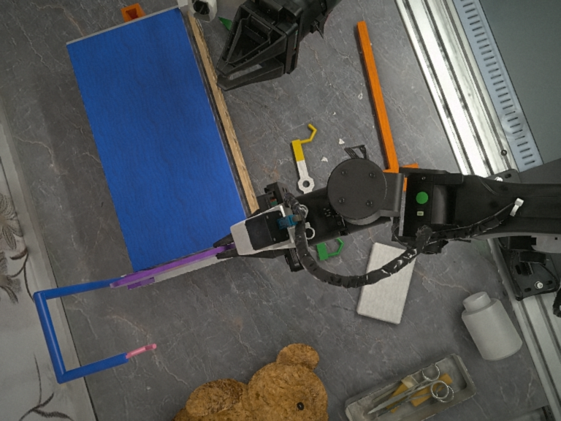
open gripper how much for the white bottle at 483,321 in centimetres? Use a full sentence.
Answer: The white bottle at 483,321 has a width of 6.3 cm.
